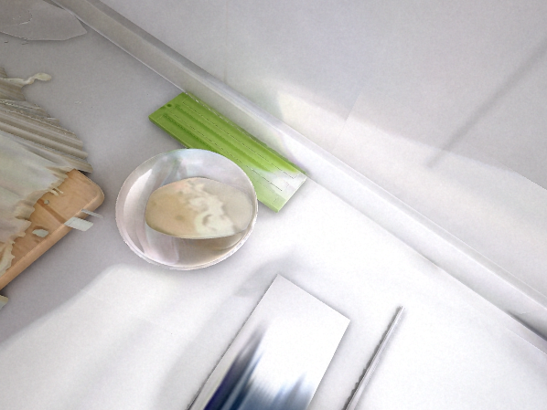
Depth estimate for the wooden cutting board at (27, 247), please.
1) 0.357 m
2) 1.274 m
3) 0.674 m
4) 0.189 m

1

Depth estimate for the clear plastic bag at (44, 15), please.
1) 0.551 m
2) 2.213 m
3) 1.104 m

1

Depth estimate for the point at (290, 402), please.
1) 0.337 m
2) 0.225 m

1

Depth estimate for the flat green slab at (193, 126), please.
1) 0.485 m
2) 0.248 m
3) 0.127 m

1

